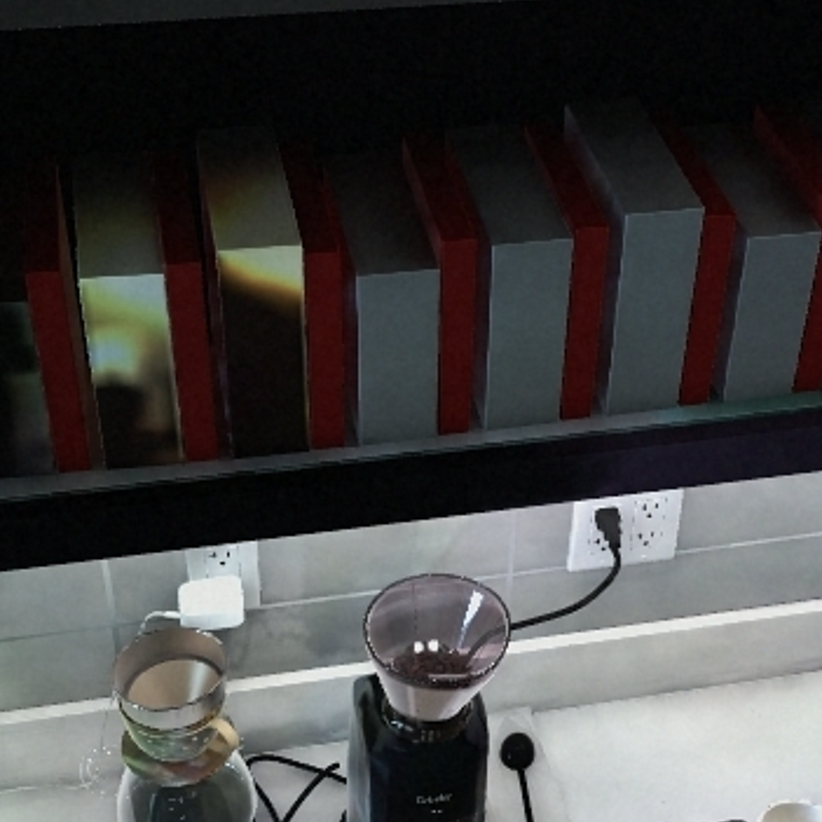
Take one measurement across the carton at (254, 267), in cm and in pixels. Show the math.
Physical size ≈ 23.1 cm
Endpoints: (242, 126), (270, 456)
Apparent size = √((270 - 242)² + (456 - 126)²) = 331 px
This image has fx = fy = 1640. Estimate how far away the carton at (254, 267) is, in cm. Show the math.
Distance from the camera = focal length · physical size / apparent size = 1640 · 23.1 / 331 = 114.5 cm
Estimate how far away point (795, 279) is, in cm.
115.7
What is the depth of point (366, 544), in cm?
164.2
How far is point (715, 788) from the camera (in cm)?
176.8
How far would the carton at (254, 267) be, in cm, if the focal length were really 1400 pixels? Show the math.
Distance from the camera = focal length · physical size / apparent size = 1400 · 23.1 / 331 = 97.7 cm
